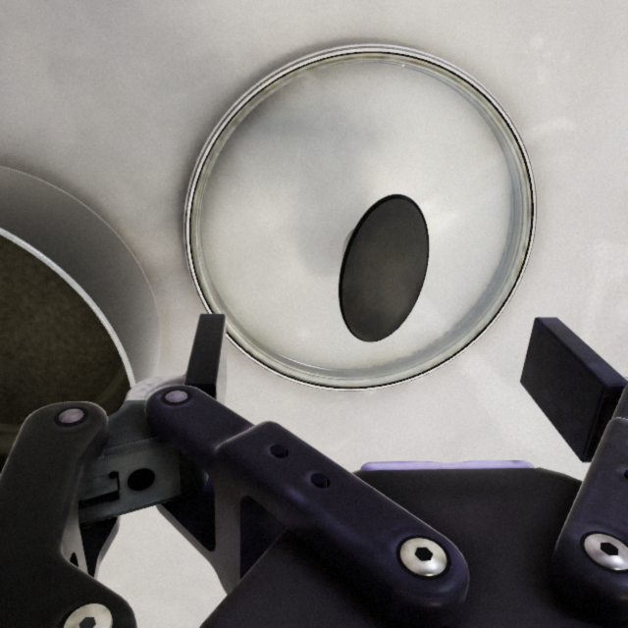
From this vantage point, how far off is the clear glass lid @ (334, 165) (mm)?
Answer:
245 millimetres.
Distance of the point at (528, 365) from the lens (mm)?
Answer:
162 millimetres.
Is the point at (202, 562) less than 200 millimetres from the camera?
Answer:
No.
